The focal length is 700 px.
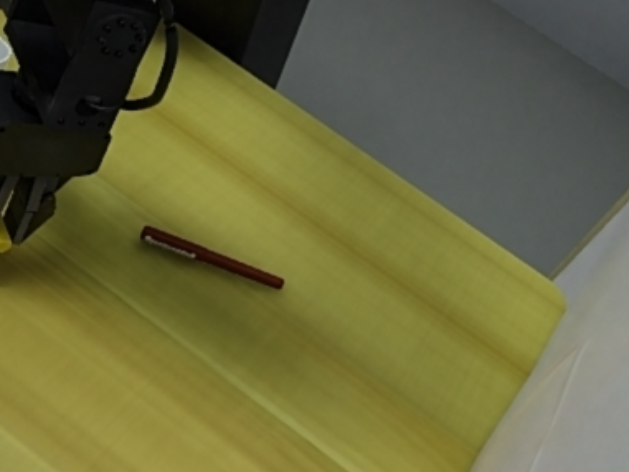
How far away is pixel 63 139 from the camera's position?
18.93 inches

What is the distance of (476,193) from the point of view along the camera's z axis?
214.6 cm

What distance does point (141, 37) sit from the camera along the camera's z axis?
41.2 centimetres

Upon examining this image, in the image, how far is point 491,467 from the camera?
1.805 feet

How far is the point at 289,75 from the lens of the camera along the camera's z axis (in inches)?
87.15

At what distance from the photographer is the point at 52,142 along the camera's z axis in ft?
1.569

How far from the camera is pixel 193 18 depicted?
94.7 centimetres

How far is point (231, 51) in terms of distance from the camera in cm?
94.6
